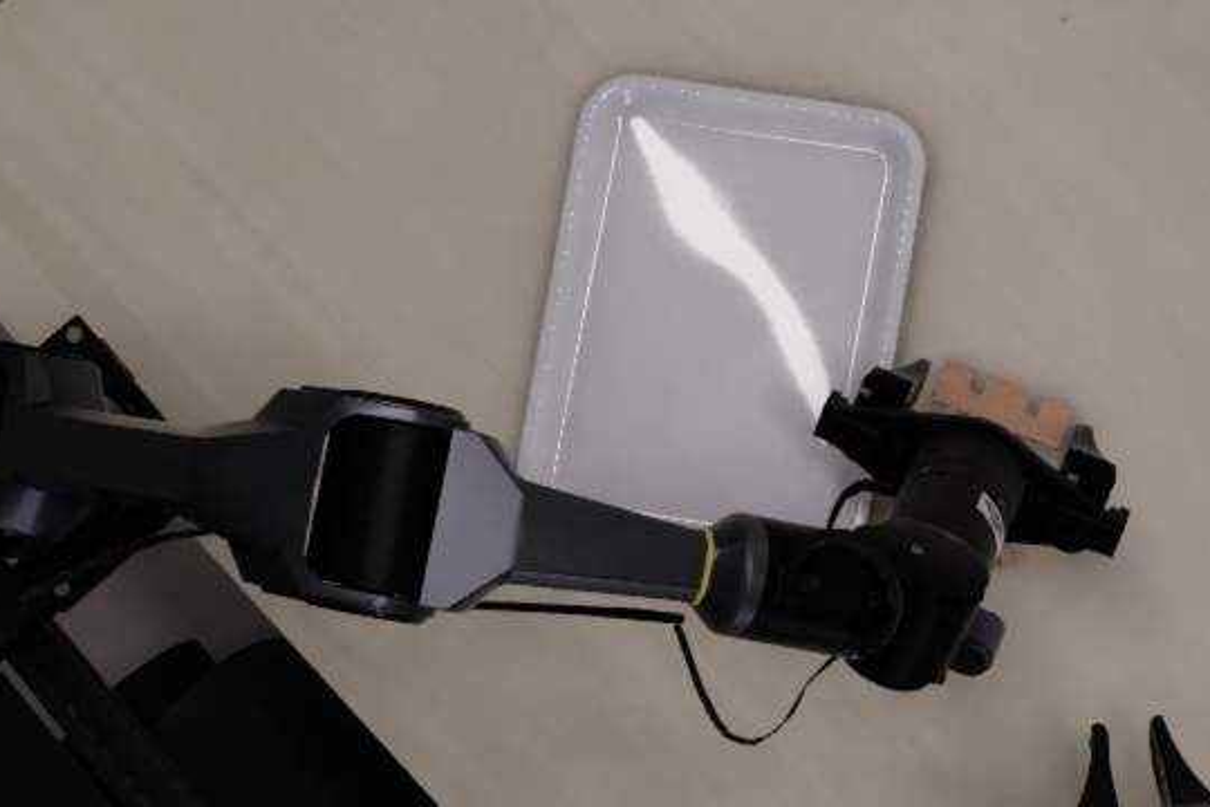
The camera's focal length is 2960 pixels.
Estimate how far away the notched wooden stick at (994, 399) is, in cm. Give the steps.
True span ≈ 7.4 cm
Opposite edges: (938, 378), (1066, 428)
Span in pixels = √((1066 - 938)² + (428 - 378)²) = 137 px
Depth = focal length · true span / span in pixels = 2960 · 7.4 / 137 = 159.9 cm
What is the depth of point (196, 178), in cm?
168.1
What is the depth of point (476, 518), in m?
1.297
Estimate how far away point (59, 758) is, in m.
1.648
